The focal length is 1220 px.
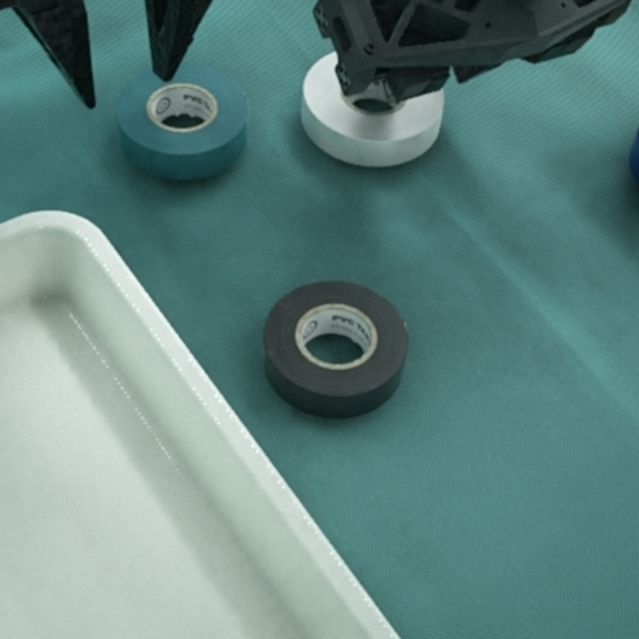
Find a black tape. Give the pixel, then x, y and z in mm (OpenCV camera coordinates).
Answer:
[338, 391], at (8, 32, 541)

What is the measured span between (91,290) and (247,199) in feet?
0.365

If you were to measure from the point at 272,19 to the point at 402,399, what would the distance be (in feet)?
0.911

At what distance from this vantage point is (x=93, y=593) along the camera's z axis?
493 mm

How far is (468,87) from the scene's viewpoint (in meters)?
0.702

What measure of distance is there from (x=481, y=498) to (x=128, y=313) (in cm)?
17.6

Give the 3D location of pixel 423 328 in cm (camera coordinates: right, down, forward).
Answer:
(5.0, 0.4, 59.2)

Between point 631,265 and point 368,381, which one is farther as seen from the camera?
point 631,265

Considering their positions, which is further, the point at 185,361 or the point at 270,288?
the point at 270,288

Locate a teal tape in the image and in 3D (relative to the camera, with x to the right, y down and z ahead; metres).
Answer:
(146,99), at (-0.092, -0.117, 0.648)

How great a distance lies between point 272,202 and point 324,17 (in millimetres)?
107

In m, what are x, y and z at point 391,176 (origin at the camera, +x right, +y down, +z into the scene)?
(0.038, -0.077, 0.654)

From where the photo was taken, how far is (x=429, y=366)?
578 mm

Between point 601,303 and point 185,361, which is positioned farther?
point 601,303

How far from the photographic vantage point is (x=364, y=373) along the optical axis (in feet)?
1.796

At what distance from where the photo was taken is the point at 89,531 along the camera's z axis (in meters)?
0.509

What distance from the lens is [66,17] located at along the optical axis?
0.548 meters

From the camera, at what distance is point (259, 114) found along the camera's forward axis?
26.63 inches

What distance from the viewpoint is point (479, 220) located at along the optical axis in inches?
25.12
